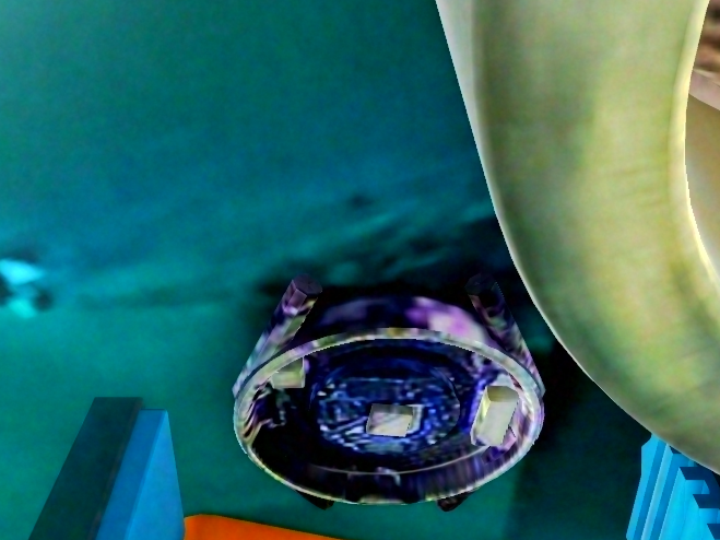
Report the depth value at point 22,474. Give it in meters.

approx. 0.133 m

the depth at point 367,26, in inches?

approx. 3.0 in

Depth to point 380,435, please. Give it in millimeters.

approx. 115 mm

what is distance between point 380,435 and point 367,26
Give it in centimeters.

approx. 6.0 cm

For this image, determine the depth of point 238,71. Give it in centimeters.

approx. 8.0 cm

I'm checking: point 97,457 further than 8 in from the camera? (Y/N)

N

